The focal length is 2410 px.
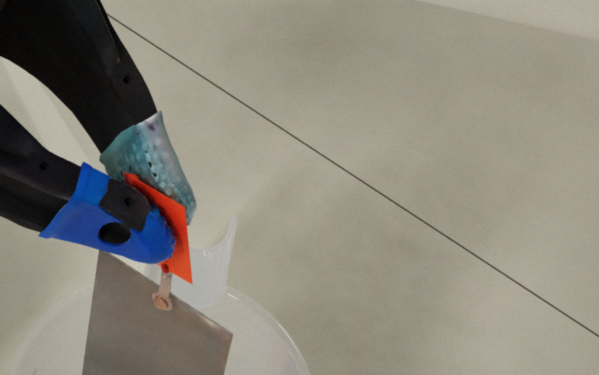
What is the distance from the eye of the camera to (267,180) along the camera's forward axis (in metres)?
0.849

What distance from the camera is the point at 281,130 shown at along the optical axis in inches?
33.86

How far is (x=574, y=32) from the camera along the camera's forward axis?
2.918 ft

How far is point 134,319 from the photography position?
0.657 m

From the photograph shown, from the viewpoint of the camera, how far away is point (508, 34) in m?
0.887

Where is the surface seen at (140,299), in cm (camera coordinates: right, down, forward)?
(-4.3, 3.0, 64.8)

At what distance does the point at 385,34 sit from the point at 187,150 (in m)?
0.088

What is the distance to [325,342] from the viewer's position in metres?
0.819

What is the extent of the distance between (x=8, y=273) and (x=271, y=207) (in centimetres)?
9.5

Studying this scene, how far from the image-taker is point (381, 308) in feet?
2.715

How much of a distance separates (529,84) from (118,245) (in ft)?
1.009

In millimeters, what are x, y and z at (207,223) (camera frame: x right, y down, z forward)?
(-32, 13, 839)

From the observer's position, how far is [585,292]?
837 mm

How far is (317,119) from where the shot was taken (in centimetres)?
86.3

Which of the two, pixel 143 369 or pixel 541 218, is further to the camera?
pixel 541 218

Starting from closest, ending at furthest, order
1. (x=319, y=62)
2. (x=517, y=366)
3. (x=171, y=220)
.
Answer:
(x=171, y=220)
(x=517, y=366)
(x=319, y=62)

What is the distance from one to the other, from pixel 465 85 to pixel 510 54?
2.2cm

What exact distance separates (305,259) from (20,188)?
0.814 ft

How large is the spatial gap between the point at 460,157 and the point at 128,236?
10.95 inches

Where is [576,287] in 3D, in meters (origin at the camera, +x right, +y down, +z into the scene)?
(0.096, 0.035, 0.838)

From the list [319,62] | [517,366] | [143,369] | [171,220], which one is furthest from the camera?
[319,62]

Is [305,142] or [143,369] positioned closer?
[143,369]

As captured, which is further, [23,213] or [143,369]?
[143,369]
